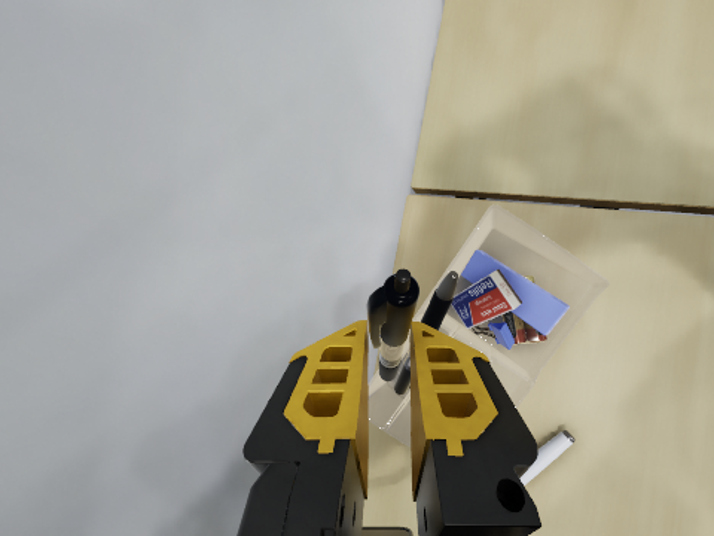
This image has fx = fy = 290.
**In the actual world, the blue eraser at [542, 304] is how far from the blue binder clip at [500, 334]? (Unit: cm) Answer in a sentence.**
The blue eraser at [542, 304] and the blue binder clip at [500, 334] are 3.5 cm apart.

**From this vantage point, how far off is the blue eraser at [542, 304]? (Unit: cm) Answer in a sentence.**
From where the picture was taken, the blue eraser at [542, 304] is about 18.4 cm away.

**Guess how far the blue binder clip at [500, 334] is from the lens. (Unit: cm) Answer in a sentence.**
Measured from the camera, the blue binder clip at [500, 334] is 20.0 cm away.

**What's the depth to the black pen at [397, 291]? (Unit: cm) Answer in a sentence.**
In this image, the depth of the black pen at [397, 291] is roughly 8.5 cm.

